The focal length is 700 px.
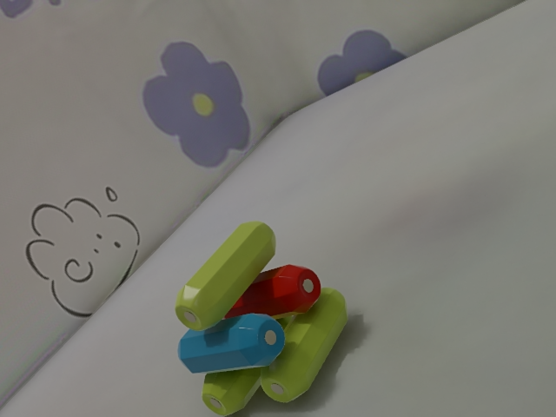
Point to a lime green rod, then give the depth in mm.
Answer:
(213, 301), 255 mm

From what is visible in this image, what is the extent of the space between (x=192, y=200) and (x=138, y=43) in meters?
0.155

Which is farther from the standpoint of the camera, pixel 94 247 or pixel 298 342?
pixel 94 247

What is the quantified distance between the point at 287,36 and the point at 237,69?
0.206 feet

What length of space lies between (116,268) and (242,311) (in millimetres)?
306

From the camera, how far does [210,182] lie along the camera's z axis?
668 millimetres

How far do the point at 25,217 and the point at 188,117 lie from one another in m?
0.196

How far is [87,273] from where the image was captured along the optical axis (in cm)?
54.9

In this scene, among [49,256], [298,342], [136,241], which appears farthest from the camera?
[136,241]

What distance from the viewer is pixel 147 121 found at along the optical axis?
0.642 m

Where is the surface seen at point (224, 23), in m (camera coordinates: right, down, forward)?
(-0.055, -0.190, 0.722)

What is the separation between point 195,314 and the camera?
254 millimetres

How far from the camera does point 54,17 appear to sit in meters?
0.613

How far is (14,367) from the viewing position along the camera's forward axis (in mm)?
488

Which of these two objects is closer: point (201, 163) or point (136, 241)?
point (136, 241)

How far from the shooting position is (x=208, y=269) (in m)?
0.263

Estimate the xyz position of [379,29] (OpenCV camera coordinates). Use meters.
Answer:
(0.099, -0.174, 0.687)

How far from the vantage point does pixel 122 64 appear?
2.106ft

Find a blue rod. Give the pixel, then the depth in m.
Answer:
(240, 336), 0.250 m
